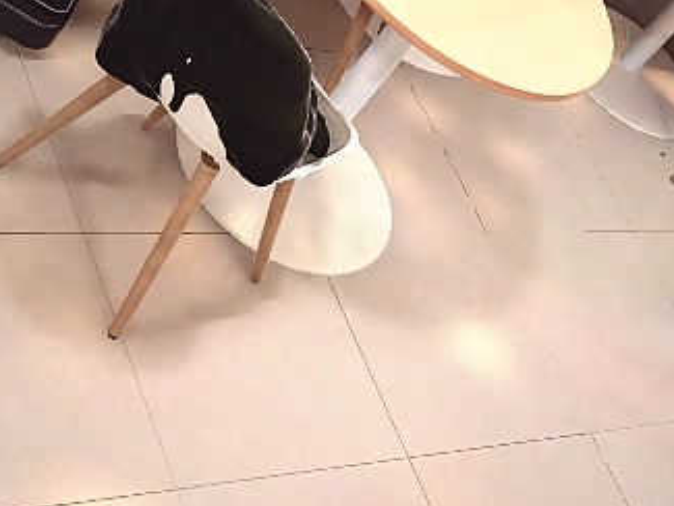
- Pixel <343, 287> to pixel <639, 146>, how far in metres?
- 1.54 meters
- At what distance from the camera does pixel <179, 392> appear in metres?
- 3.15 meters
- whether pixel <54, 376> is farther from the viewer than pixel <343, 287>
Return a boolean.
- false
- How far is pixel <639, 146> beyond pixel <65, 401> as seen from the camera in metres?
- 1.78 meters
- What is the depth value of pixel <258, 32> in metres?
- 2.60 meters
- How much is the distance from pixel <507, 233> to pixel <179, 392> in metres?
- 1.27 meters
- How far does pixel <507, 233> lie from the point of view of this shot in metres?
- 4.10 meters
